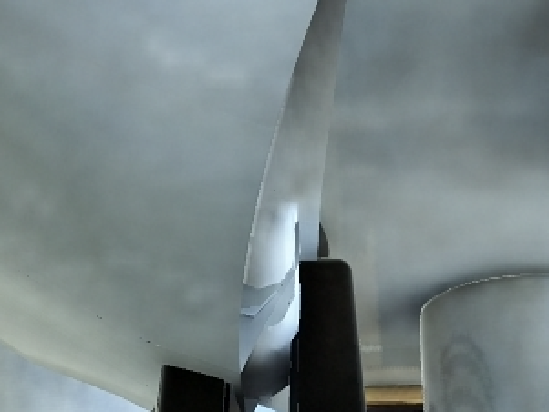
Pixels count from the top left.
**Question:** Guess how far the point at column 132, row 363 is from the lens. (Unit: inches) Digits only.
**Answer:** 3.6

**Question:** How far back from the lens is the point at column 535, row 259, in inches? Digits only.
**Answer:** 11.5

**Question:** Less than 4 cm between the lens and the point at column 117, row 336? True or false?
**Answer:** False.

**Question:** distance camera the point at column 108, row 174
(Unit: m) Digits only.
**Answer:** 0.055

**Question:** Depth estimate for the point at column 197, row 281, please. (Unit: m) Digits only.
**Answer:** 0.059

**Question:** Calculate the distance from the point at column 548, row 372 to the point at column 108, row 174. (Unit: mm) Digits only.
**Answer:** 260

